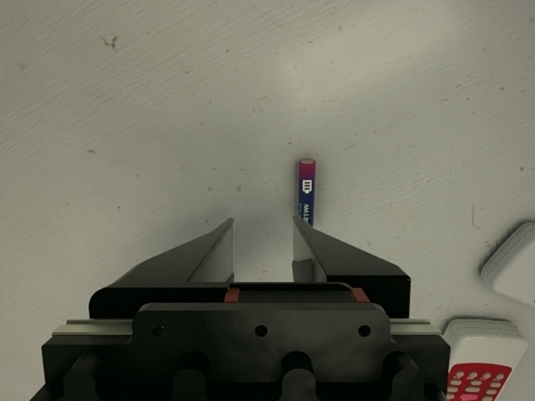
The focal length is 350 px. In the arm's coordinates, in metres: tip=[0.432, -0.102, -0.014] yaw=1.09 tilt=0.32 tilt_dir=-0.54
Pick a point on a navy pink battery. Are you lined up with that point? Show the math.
Navy pink battery: pixel (306, 208)
Going straight down, the gripper lands at: (267, 189)
Error right in the image ≈ 0.023 m
Error up in the image ≈ -0.008 m
Image right, in the arm's axes = (cos(yaw), sin(yaw)) = (cos(1.09), sin(1.09)) = (0.462, 0.887)
Image up, in the arm's axes = (-sin(yaw), cos(yaw)) = (-0.887, 0.462)
Move = error right × image right + error up × image up = 0.023 × (0.462, 0.887) + (-0.008) × (-0.887, 0.462) = (0.018, 0.017) m
Goal = tip + move = (0.432, -0.102) + (0.018, 0.017) = (0.450, -0.085) m
Distance to move = √(0.018² + 0.017²) = 0.025 m
Lined up (within 0.02 m)? 0.025 ≥ 0.02, so no
